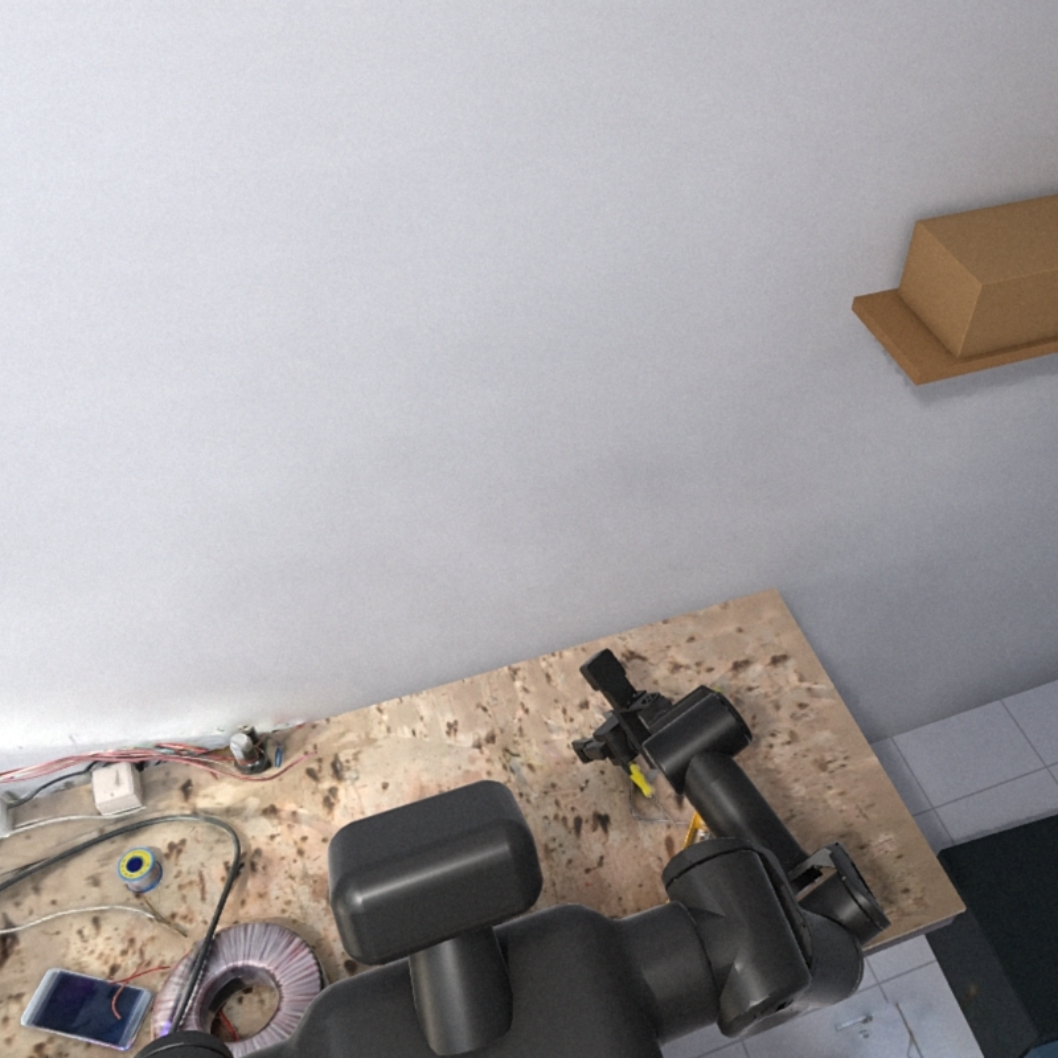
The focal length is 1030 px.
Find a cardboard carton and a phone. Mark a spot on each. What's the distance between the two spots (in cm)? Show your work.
Cardboard carton: at (962, 295), depth ~ 126.6 cm
Phone: at (77, 1004), depth ~ 134.1 cm
Difference across the image ~ 144.1 cm
Depth difference = 134.1 - 126.6 = 7.5 cm
Straight-line distance = sqrt(difference across the image**2 + depth difference**2) = sqrt(144.1**2 + 7.5**2) = 144.3 cm
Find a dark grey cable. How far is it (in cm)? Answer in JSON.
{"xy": [197, 970], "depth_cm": 129.5}
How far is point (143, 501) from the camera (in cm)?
122.0
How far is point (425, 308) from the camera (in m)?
1.168
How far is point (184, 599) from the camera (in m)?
1.355
